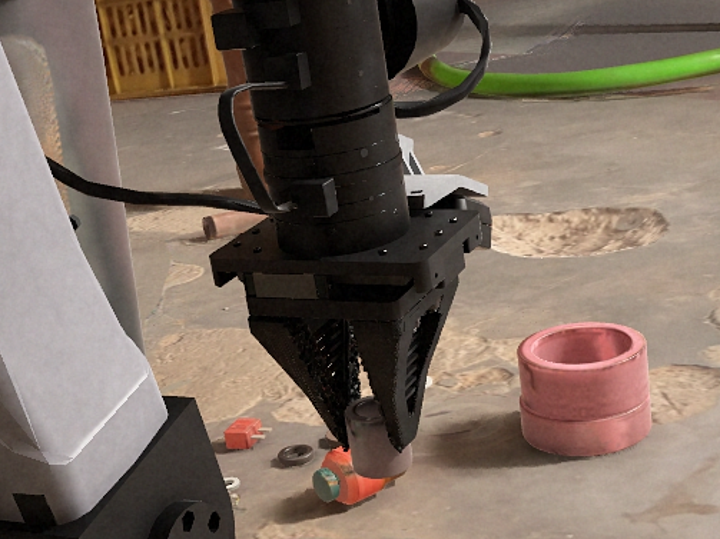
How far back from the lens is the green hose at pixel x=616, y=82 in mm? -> About 1599mm.
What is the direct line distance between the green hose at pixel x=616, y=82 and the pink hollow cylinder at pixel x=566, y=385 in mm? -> About 1027mm.
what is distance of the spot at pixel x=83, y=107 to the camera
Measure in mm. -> About 736mm.
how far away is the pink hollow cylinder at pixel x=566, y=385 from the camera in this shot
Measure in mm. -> About 644mm.
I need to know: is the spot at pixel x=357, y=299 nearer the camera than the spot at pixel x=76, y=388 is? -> No.
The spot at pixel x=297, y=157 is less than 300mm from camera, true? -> No.
